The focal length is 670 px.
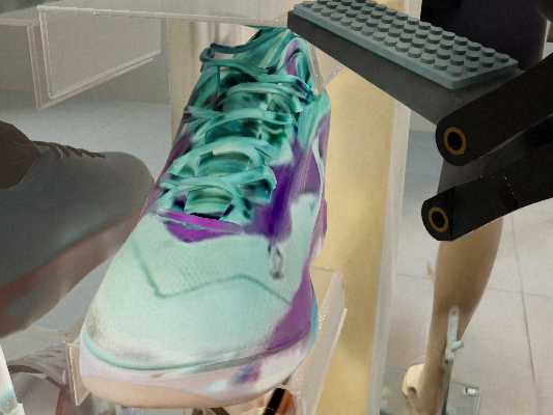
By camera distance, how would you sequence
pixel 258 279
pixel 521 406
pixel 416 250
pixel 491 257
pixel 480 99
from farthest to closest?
1. pixel 416 250
2. pixel 521 406
3. pixel 491 257
4. pixel 258 279
5. pixel 480 99

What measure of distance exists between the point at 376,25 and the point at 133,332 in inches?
6.20

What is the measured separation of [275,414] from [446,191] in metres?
0.314

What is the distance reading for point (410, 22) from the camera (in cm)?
17.4

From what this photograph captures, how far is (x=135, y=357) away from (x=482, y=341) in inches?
58.98

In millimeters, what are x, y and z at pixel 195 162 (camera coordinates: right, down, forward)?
(-41, -23, 341)

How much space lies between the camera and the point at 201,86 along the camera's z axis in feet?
1.232

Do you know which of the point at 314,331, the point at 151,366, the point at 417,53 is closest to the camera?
the point at 417,53

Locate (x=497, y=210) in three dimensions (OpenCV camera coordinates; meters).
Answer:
(0.045, 0.001, 0.137)

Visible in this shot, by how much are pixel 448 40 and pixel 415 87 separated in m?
0.021

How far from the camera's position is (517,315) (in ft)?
5.703

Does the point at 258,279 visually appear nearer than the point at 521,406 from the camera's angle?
Yes

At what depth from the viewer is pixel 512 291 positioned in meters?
1.855

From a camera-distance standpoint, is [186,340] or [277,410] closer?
[186,340]

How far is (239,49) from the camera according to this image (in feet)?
1.266

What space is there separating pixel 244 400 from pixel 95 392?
0.064m

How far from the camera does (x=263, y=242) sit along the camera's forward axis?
0.324m

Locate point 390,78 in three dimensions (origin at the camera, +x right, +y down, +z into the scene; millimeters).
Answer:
(27, -31, 159)

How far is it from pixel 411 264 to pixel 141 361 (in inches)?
70.22

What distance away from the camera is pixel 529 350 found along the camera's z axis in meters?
1.601

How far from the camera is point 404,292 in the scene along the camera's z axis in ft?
6.015

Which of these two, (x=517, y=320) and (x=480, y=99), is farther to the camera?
(x=517, y=320)

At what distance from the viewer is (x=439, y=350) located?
1231 millimetres
